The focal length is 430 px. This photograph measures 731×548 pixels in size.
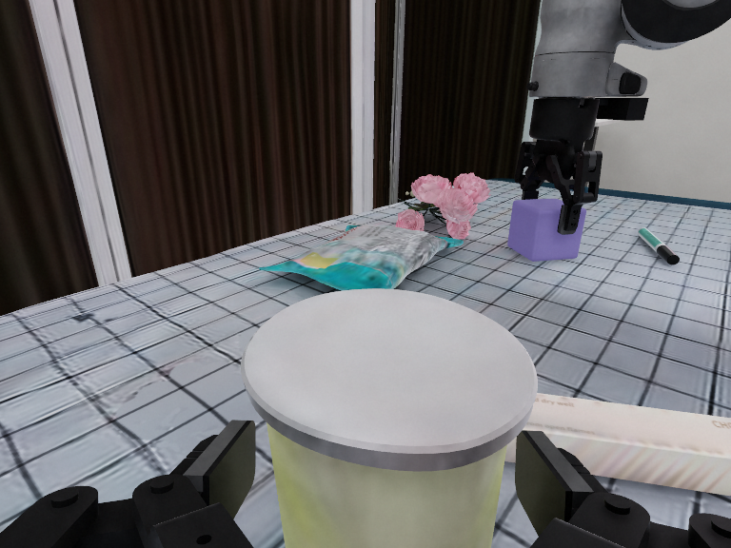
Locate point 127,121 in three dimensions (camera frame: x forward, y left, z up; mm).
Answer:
(535, 298, 191)

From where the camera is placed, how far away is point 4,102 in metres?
0.428

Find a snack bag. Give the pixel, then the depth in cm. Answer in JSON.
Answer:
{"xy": [388, 252], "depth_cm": 48.8}

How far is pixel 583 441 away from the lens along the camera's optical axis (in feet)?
0.786

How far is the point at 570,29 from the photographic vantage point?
0.474 metres

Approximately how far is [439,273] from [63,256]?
17.59 inches

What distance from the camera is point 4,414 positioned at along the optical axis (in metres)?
0.295

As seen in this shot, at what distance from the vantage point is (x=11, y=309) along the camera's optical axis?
1.545ft

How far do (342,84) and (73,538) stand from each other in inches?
33.93

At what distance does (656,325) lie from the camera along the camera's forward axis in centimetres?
41.2

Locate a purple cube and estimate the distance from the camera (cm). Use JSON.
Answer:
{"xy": [536, 233], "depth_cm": 55.5}

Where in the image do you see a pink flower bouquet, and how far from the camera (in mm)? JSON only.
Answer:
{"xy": [464, 188], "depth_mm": 625}

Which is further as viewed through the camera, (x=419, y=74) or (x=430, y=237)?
(x=419, y=74)

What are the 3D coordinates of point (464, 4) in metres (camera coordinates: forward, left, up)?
(1.263, -0.293, 0.796)

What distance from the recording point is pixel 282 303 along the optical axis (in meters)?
0.455

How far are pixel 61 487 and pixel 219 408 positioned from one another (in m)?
0.094

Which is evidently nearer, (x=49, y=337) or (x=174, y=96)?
(x=49, y=337)

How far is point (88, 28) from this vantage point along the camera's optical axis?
0.482m

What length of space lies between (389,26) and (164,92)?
2.548ft

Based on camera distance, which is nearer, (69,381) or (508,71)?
(69,381)
